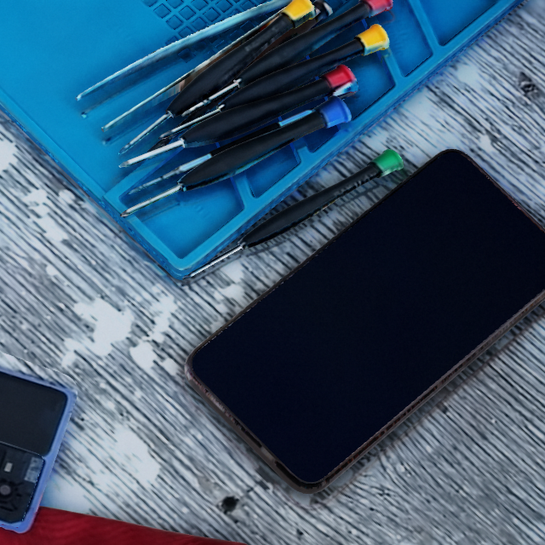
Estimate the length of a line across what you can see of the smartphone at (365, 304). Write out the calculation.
Real size ≈ 8.3 cm
Opposite edges: (317, 248), (439, 390)
Size in the image = sqrt((439 - 317)^2 + (390 - 248)^2) = 187 px
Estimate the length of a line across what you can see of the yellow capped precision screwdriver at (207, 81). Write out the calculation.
Real size ≈ 11.5 cm
Opposite edges: (119, 150), (311, 2)
Size in the image = sqrt((311 - 119)^2 + (150 - 2)^2) = 242 px
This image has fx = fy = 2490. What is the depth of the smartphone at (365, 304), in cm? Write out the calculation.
Distance from the camera = focal length * real size / size in the image = 2490 * 8.3 / 187 = 110.5 cm
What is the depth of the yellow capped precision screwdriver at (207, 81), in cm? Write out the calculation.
Distance from the camera = focal length * real size / size in the image = 2490 * 11.5 / 242 = 118.3 cm
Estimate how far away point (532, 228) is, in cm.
110.5
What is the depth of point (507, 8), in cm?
116.2
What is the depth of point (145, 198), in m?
1.103
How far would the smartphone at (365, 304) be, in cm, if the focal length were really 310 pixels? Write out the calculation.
Distance from the camera = focal length * real size / size in the image = 310 * 8.3 / 187 = 13.8 cm
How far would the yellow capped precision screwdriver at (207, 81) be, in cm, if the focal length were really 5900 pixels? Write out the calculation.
Distance from the camera = focal length * real size / size in the image = 5900 * 11.5 / 242 = 280.4 cm
